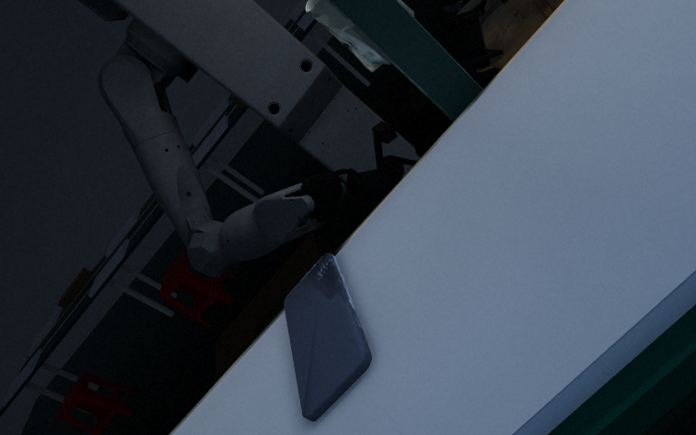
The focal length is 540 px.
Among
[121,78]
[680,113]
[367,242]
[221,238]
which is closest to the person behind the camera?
[680,113]

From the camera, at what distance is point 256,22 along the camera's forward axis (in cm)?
115.1

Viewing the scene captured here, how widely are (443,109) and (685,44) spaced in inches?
8.95

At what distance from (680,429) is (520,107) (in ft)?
1.496

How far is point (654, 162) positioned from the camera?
0.322 meters

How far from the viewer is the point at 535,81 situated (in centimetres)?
46.7

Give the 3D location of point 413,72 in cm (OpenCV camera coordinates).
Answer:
(6.3, -14.0, 52.2)

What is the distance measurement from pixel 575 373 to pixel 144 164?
1107 millimetres

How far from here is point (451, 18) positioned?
2.908 ft

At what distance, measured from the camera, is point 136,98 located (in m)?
1.186

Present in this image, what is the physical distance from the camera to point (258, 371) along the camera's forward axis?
0.555 metres

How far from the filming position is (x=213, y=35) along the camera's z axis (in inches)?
44.59

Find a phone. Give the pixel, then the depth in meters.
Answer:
[317,298], 0.525 meters

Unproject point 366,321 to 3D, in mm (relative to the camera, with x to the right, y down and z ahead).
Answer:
(16, 88, 457)

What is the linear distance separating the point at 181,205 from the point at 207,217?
7.1cm

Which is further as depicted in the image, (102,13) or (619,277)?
(102,13)

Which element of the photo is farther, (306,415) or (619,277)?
(306,415)

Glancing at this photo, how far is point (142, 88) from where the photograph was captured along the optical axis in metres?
1.185
